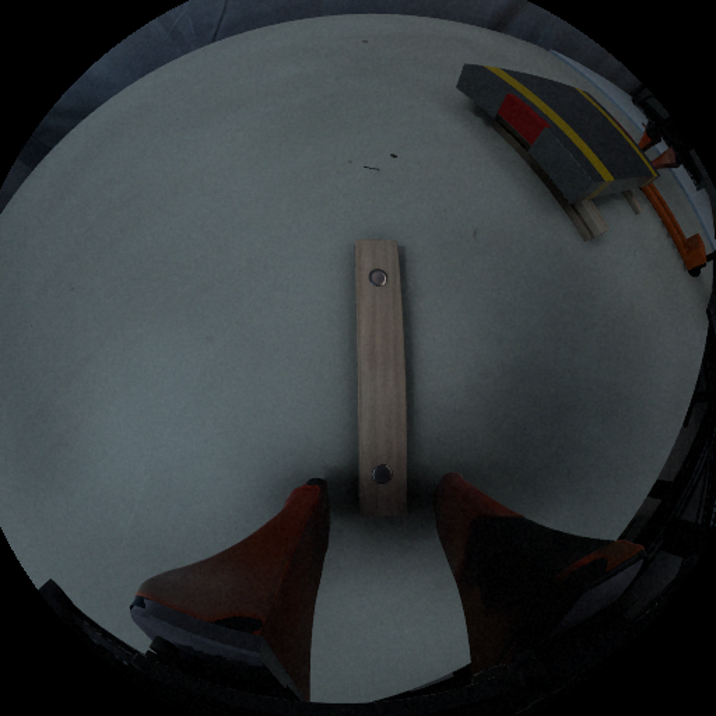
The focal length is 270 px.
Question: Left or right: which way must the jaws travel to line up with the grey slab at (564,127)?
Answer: Pretty sure it's right.

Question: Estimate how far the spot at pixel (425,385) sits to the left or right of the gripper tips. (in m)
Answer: Roughly 0.02 meters to the right for the spot at pixel (425,385).

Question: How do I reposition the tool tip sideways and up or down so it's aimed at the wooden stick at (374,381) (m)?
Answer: Move 0.00 meters to the left and 0.04 meters up.

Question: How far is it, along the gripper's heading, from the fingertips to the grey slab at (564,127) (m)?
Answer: 0.03 meters along the approach axis.

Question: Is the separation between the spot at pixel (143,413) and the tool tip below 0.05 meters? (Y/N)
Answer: N

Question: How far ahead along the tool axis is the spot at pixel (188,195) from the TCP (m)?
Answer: That'd be 0.04 meters.

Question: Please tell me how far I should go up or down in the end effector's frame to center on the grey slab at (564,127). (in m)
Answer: That's 0.19 meters up, gripper frame.

